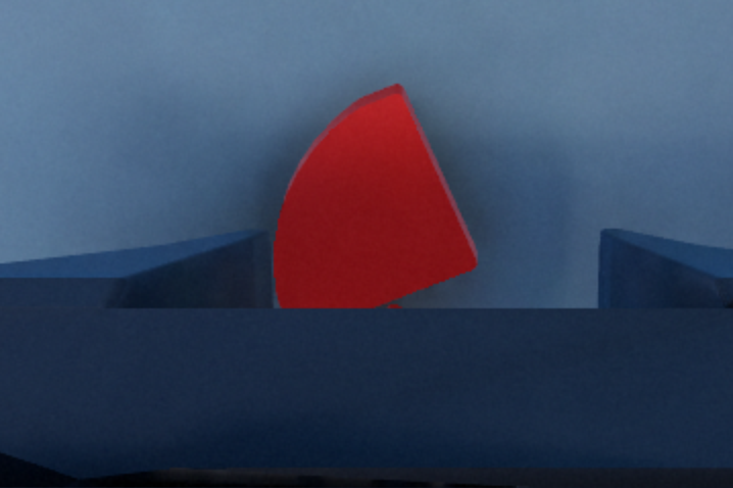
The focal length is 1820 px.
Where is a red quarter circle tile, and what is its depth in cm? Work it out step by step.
Position in the image: (370, 197)
Edge pixels: (320, 133), (388, 302)
Span in the image = √((388 - 320)² + (302 - 133)²) = 182 px
Physical span ≈ 2.4 cm
Depth = focal length × physical span / span in the image = 1820 × 2.4 / 182 = 24.0 cm
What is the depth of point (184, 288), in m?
0.16
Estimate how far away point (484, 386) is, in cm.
12.5
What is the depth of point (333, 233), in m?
0.23
